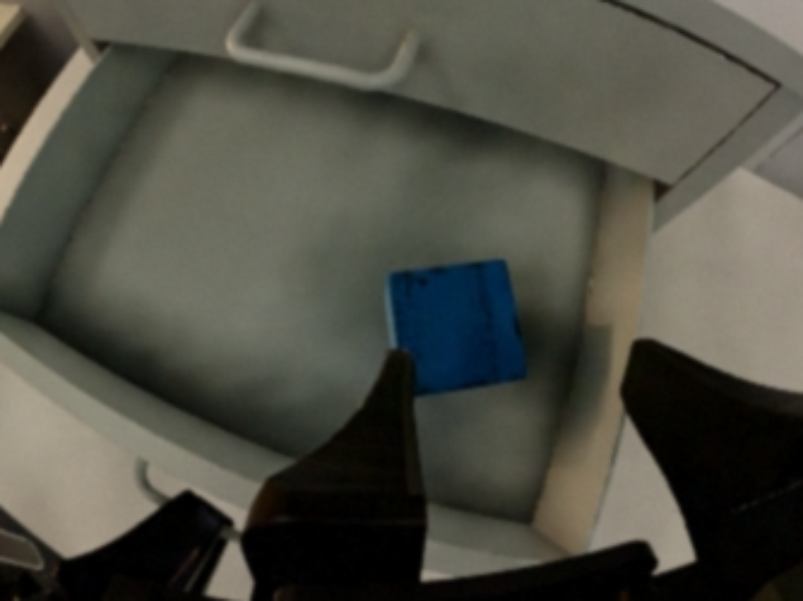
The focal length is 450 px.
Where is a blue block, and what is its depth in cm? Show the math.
Location: (482, 325)
Endpoints: (389, 337), (516, 316)
Span in the image = √((516 - 389)² + (337 - 316)²) = 129 px
True span ≈ 5.1 cm
Distance from the camera = focal length · true span / span in the image = 450 · 5.1 / 129 = 17.8 cm
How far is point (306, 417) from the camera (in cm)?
20.0
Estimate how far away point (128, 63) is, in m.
0.229
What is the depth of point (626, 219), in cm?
20.5
